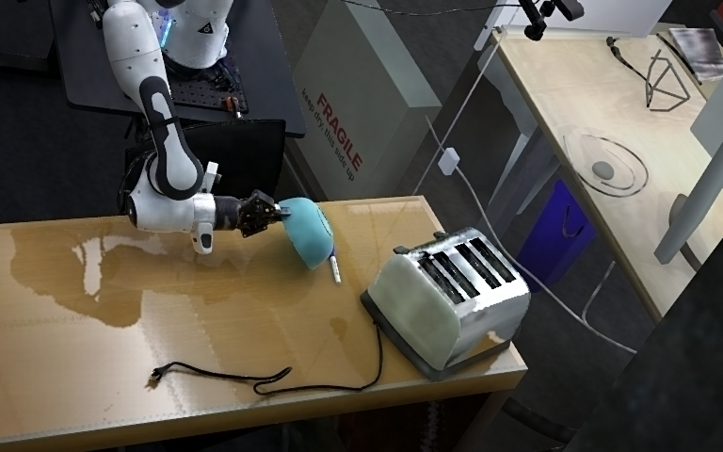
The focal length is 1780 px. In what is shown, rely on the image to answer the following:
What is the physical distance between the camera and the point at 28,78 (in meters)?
5.324

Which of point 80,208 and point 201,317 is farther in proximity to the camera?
point 80,208

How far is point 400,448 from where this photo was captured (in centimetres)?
438.2

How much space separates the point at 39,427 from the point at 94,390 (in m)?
0.158

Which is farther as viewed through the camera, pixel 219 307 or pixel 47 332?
pixel 219 307

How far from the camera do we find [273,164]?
416.7 cm

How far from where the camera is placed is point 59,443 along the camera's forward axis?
3.434m

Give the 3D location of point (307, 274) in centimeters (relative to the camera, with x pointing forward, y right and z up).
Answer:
(399.1, -12.1, -10.9)

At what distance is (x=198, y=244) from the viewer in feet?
12.561

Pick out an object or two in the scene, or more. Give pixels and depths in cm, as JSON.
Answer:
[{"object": "teal bowl", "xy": [314, 225], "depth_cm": 390.5}, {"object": "black power cord", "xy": [159, 374], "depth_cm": 358.5}, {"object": "toaster", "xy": [438, 322], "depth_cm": 384.6}]

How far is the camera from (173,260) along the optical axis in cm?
385.8

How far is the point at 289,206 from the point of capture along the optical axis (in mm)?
3924

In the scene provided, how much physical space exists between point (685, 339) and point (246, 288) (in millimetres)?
1003

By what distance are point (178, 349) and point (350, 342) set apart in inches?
16.27

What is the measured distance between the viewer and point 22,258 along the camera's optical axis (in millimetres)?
3691

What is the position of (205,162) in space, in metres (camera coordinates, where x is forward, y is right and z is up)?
(4.070, -0.356, 0.145)

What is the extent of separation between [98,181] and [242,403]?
1647 mm

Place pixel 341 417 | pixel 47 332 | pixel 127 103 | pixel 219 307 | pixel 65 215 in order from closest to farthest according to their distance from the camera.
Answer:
1. pixel 47 332
2. pixel 219 307
3. pixel 127 103
4. pixel 341 417
5. pixel 65 215
